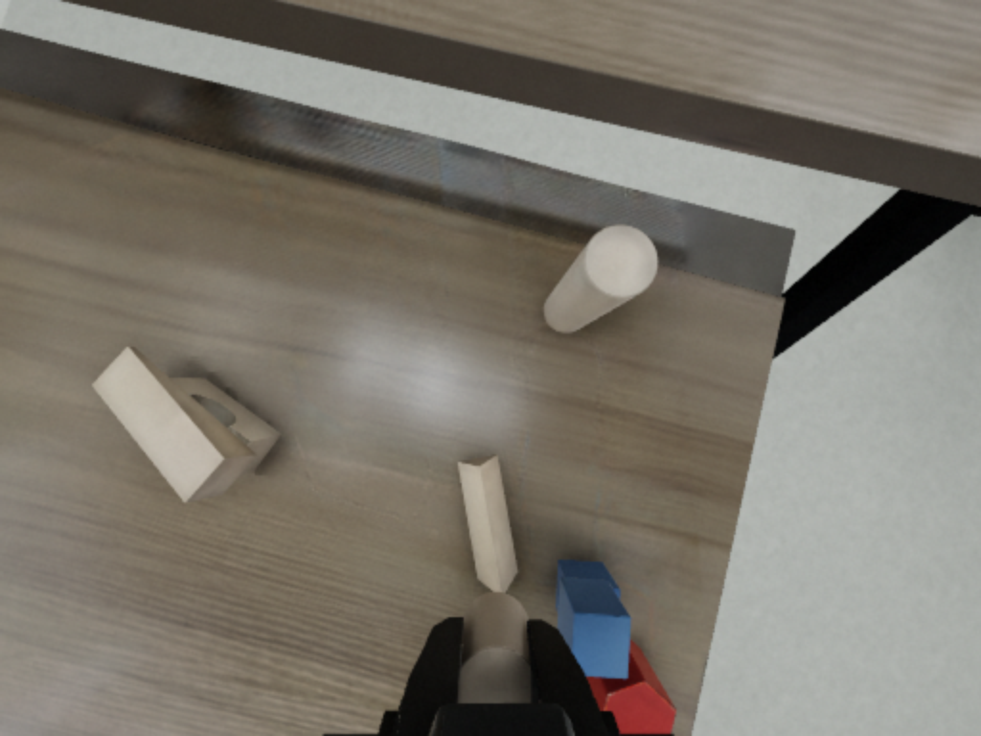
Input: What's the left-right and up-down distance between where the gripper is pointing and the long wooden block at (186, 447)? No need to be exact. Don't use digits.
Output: Six inches to the left, then three inches up.
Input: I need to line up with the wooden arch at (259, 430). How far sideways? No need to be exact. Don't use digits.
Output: Six inches to the left.
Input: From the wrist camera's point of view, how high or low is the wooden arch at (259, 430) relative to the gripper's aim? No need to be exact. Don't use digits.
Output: Three inches up.
